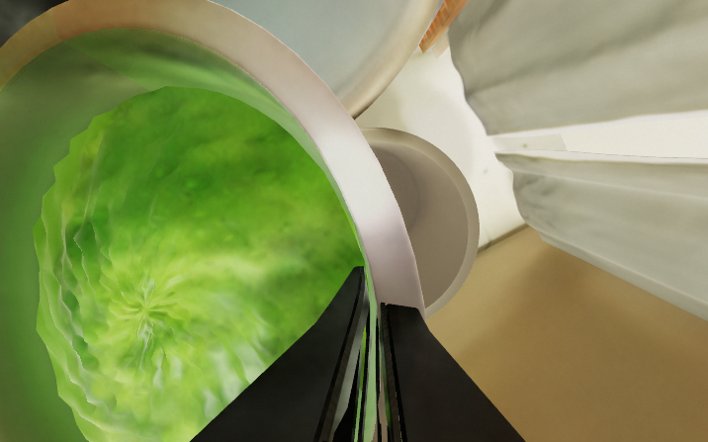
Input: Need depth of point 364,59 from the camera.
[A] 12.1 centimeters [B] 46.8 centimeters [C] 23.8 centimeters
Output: C
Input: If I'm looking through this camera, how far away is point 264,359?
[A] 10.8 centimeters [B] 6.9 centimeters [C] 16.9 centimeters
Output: A
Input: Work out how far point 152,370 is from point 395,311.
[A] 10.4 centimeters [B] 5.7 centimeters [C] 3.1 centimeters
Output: A
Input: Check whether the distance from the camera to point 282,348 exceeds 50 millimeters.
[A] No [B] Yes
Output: B
